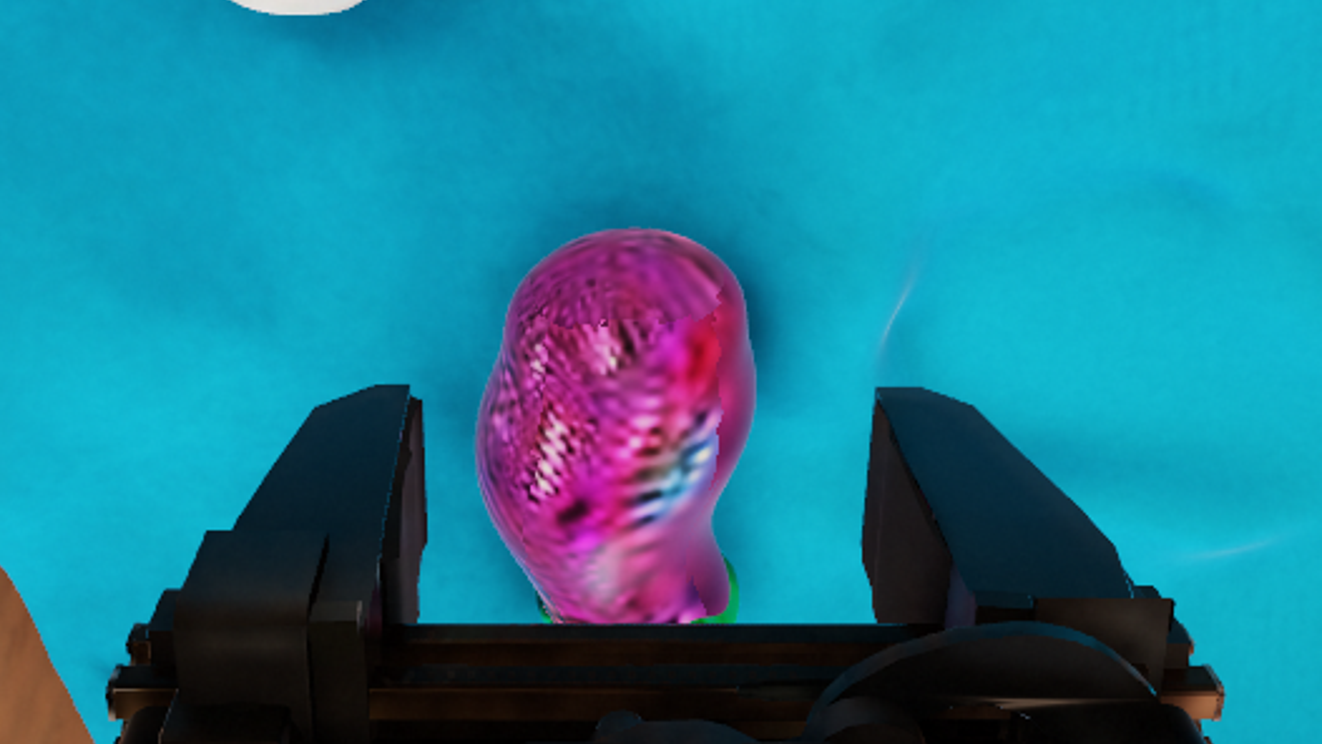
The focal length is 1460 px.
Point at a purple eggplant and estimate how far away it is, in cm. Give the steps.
Pixel: (619, 333)
Endpoints: (475, 424), (751, 424)
Apparent span = 751 - 475 = 276 px
True span ≈ 3.4 cm
Distance from the camera = focal length × true span / apparent span = 1460 × 3.4 / 276 = 18.0 cm
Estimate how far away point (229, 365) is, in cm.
20.1
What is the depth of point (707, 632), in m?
0.140
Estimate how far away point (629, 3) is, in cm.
18.4
